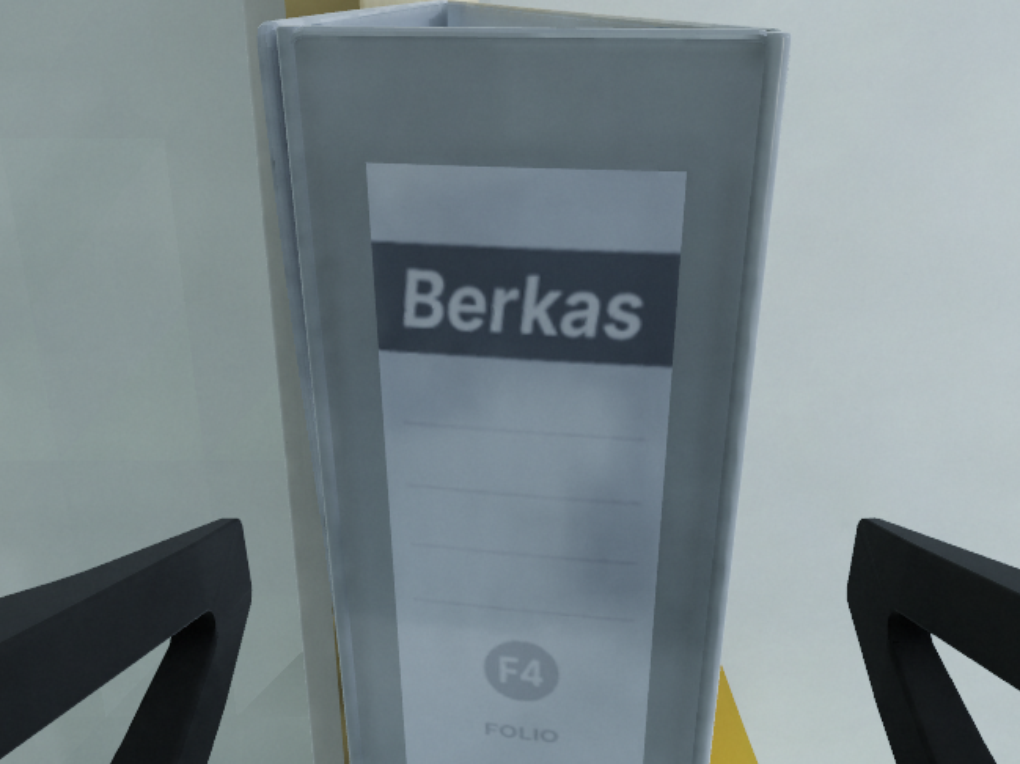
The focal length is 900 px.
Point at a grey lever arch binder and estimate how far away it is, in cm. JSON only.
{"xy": [583, 231], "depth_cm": 13.2}
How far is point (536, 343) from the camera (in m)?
0.140
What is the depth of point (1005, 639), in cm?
9.2
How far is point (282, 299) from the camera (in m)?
0.337
